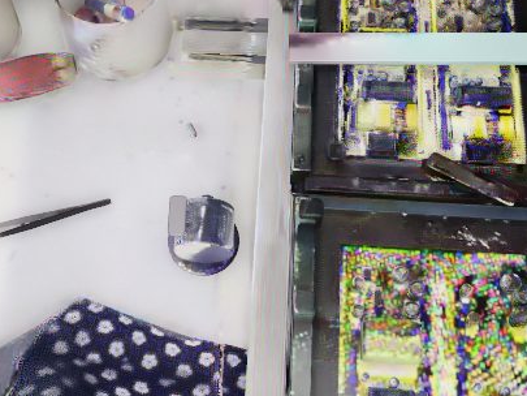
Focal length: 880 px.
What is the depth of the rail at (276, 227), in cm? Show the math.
Actual size ≈ 2.4 cm
Opposite edges: (256, 226), (291, 228)
Size in the image = √((291 − 256)² + (228 − 226)²) = 35 px
Depth = focal length × actual size / size in the image = 880 × 2.4 / 35 = 60.3 cm
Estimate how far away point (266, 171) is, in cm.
61.5
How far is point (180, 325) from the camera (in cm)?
63.5
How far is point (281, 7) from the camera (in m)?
0.677
